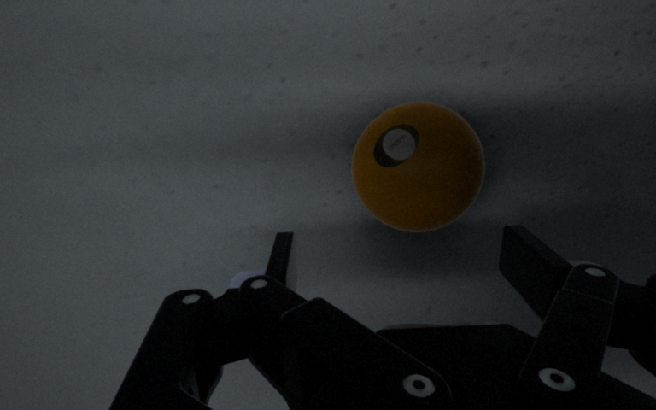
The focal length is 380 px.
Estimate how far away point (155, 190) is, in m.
0.21
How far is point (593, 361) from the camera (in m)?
0.07
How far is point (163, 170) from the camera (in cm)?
21.0
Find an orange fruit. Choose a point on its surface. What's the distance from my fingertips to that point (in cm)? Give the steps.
Where the fingertips would meet: at (392, 237), depth ≈ 17.2 cm
Orange fruit: at (435, 162), depth ≈ 15.5 cm
Ahead = object depth - fingertip depth = 15.5 - 17.2 = -1.7 cm
Right of the fingertips ≈ 1.4 cm
Down from the fingertips ≈ -3.1 cm
Total distance = √(ahead² + right² + down²) = √((-1.7)² + 1.4² + (-3.1)²) = 3.8 cm
